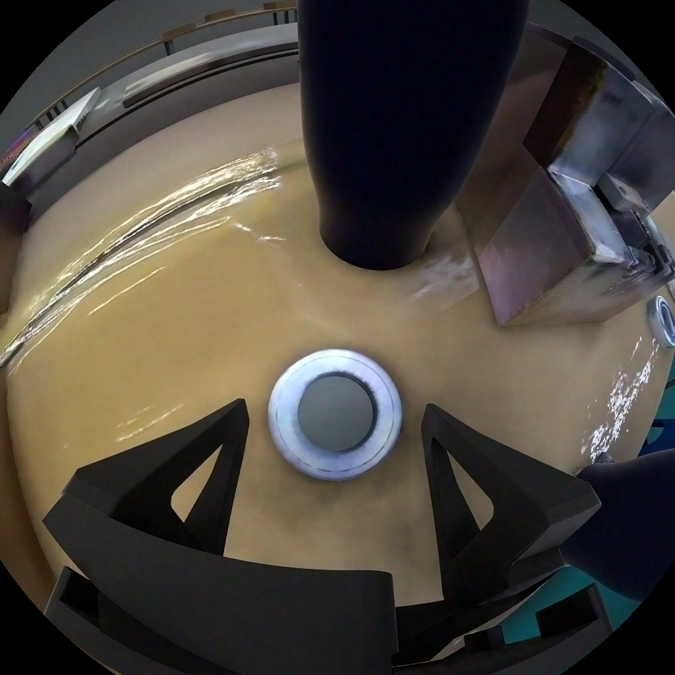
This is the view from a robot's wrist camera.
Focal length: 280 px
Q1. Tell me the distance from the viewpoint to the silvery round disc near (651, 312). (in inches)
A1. 6.0 inches

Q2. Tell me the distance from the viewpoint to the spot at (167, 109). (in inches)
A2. 10.9 inches

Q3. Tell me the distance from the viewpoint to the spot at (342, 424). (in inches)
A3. 4.6 inches

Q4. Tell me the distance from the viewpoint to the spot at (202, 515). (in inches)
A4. 3.1 inches

